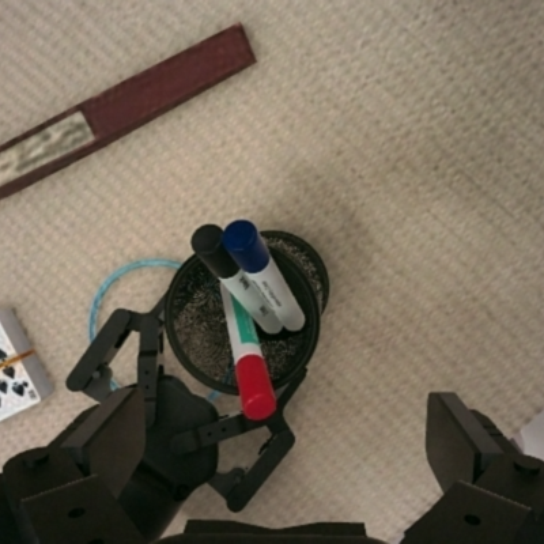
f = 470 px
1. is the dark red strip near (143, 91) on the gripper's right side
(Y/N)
N
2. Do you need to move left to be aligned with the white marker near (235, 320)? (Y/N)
Y
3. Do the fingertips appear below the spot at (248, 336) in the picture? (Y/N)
Y
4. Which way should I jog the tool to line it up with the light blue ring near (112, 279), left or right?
Left
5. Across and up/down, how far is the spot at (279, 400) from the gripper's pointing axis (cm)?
Left: 0.8 cm and down: 6.5 cm
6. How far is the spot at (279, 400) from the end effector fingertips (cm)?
About 16.7 cm
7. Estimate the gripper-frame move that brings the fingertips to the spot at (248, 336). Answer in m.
Left: 0.026 m, down: 0.015 m and forward: 0.131 m
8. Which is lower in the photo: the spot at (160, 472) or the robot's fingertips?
The spot at (160, 472)
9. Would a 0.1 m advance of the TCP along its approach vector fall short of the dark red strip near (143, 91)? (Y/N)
Y
